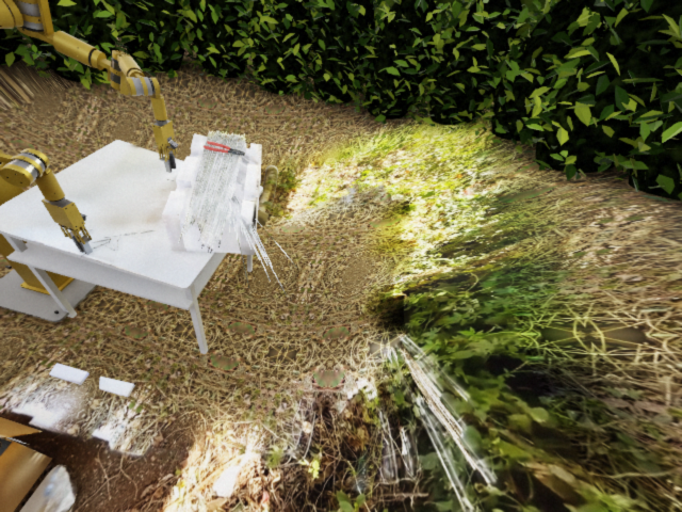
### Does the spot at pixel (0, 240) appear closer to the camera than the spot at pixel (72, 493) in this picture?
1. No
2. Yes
1.

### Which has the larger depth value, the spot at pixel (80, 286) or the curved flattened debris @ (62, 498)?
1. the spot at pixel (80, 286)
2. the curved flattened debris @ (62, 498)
1.

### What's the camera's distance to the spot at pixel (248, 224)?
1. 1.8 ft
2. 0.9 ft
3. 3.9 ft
3.

